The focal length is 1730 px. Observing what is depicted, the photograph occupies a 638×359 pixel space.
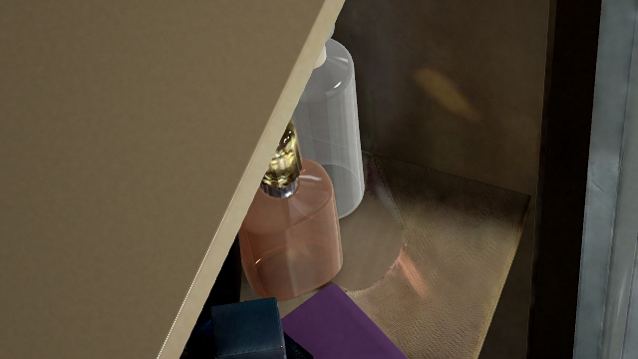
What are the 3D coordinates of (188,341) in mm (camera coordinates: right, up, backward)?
(-61, -76, -812)

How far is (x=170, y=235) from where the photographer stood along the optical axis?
1.488 ft

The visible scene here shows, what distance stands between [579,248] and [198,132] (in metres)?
1.614

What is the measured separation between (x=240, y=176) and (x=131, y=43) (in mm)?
57

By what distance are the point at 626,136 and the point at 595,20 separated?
0.801m

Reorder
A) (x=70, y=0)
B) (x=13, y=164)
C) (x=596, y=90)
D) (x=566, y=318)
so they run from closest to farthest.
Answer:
(x=13, y=164), (x=70, y=0), (x=596, y=90), (x=566, y=318)

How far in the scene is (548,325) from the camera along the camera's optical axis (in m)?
2.225

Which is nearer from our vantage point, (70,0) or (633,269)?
(70,0)

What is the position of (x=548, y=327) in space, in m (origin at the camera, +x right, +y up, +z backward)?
(0.296, -0.191, -2.229)

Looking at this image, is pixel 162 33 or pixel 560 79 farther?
pixel 560 79

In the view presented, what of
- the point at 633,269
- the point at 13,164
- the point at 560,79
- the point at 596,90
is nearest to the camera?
the point at 13,164

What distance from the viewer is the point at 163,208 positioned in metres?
0.458

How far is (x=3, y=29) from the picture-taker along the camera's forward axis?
0.496 metres

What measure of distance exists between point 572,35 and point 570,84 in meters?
0.081

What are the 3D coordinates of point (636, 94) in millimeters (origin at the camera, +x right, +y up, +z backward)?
(166, 45, -904)

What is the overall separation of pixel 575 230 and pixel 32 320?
1618mm

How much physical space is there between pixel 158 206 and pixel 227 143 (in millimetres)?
27

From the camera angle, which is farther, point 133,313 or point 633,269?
point 633,269

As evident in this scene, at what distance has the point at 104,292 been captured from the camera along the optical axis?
1.461ft

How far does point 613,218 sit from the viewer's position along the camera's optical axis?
0.961 metres

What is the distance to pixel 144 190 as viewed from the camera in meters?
0.462

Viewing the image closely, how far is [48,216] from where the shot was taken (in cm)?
46.0

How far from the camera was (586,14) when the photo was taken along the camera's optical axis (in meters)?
1.690
